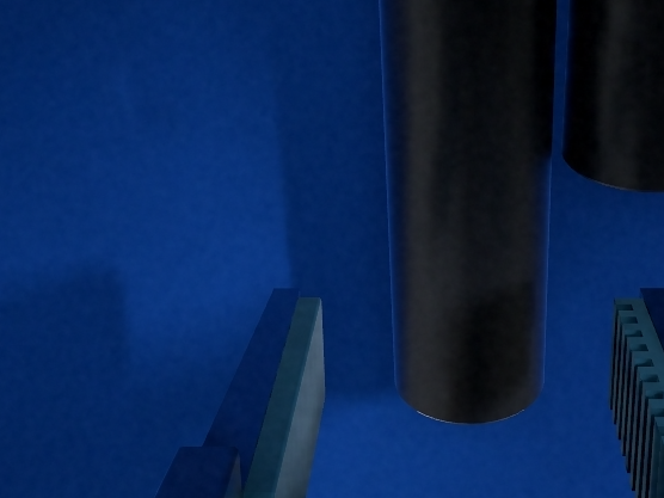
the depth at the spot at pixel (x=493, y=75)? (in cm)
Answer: roughly 15.5 cm
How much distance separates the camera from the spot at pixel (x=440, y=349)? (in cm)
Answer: roughly 17.8 cm
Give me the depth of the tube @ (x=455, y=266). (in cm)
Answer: roughly 17.0 cm
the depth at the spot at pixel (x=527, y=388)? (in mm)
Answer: roughly 184 mm
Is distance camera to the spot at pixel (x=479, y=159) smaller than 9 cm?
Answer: no
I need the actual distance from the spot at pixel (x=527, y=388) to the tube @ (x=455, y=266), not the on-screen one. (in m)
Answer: roughly 0.027 m
